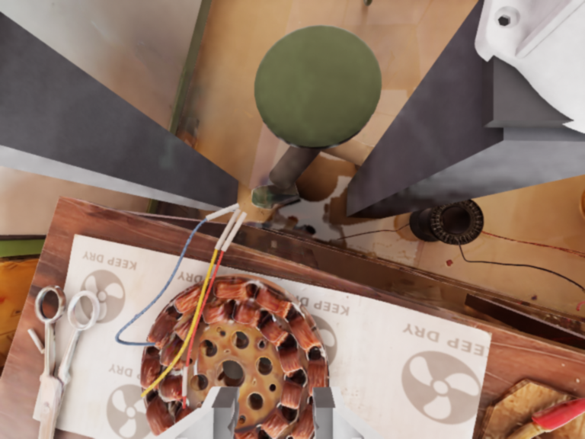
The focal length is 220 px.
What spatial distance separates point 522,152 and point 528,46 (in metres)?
0.078

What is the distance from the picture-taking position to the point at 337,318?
16.2 centimetres

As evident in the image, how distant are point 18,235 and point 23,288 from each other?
13.1 centimetres

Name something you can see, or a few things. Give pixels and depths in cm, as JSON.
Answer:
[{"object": "wooden board", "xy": [527, 394], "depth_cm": 15.0}, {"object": "blue wire", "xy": [122, 330], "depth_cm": 13.0}, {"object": "stool", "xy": [311, 88], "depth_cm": 51.3}, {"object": "yellow wire", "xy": [227, 230], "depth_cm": 15.7}, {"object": "metal scissors", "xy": [55, 386], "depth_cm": 17.4}]

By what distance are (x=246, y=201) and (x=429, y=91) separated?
2.649 feet

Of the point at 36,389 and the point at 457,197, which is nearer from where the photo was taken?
the point at 36,389

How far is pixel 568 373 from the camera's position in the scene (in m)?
0.151

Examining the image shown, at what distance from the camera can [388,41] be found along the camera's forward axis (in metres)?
0.978

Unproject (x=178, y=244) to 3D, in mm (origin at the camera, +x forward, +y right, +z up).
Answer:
(182, -93, -20)

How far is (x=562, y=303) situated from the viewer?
853mm

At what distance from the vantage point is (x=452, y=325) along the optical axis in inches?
5.57

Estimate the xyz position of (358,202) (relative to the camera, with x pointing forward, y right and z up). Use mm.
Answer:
(702, 207, 54)

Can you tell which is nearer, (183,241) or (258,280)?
(258,280)

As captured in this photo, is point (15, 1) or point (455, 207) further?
point (455, 207)

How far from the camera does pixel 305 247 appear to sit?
50.9cm

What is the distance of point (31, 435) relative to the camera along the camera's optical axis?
0.183m

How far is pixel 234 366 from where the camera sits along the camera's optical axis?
6.55 inches

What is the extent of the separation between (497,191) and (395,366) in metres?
0.326
